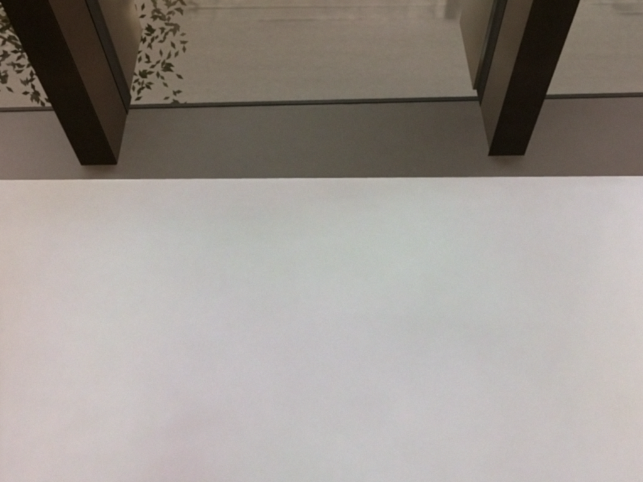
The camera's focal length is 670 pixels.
(1) How do pixel 465,462 and pixel 260,250 compare, which is closer to the camera?
Solution: pixel 465,462
(2) Camera-wise, pixel 352,159 or pixel 383,290, which is closer?
Solution: pixel 383,290
(3) i need the depth for pixel 620,390
In centimetres, please. Roughly is fine.
Solution: 32 centimetres
(4) Pixel 352,159 from pixel 383,290, distance? In centimetres, please. Roughly is fine.
Solution: 91 centimetres
(5) distance from camera to pixel 455,131? In centimetres, please. Roughly is fine.
Solution: 128 centimetres
(6) What's the camera depth reading for pixel 571,357? In centimetres, please. Roughly is fine.
Solution: 33 centimetres
